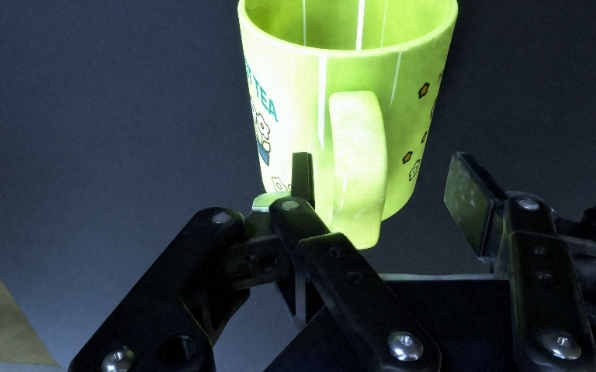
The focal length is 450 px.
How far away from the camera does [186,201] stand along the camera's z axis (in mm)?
325

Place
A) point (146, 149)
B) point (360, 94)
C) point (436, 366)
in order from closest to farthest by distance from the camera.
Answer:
point (436, 366)
point (360, 94)
point (146, 149)

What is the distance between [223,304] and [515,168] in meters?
0.250

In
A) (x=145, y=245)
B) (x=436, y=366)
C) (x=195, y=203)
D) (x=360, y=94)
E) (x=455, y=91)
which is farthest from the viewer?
(x=145, y=245)

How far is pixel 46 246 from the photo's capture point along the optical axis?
362 millimetres

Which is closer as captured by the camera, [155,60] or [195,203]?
[155,60]

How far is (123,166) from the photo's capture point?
0.983ft

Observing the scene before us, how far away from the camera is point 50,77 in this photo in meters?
0.251

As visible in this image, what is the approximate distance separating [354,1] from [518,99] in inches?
4.68

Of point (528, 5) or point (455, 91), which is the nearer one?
point (528, 5)

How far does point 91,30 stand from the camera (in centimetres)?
23.2

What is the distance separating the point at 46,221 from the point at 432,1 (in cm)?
30.9

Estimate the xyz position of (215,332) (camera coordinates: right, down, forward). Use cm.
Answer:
(-2.1, 3.7, 11.2)

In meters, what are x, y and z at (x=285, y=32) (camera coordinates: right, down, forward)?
(-0.006, -0.074, 0.216)

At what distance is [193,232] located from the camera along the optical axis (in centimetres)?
11.1

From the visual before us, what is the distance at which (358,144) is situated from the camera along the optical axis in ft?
0.469

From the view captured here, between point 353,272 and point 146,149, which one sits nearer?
point 353,272

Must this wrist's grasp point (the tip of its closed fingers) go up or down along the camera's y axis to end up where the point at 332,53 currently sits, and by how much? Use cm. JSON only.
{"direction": "up", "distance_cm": 3.9}

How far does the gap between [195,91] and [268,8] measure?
3.14 inches

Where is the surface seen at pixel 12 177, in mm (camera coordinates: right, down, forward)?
(-196, -6, 307)

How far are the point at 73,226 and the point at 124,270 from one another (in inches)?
2.52

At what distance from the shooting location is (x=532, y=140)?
28.4 centimetres

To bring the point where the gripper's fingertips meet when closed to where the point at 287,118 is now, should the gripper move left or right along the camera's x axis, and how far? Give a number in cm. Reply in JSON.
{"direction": "left", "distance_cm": 3.5}

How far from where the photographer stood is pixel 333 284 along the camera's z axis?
8.7 cm

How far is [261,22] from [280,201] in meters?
0.105

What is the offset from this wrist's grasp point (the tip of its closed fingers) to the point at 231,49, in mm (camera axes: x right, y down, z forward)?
(-66, -68, 68)

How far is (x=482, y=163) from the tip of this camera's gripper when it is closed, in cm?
15.7
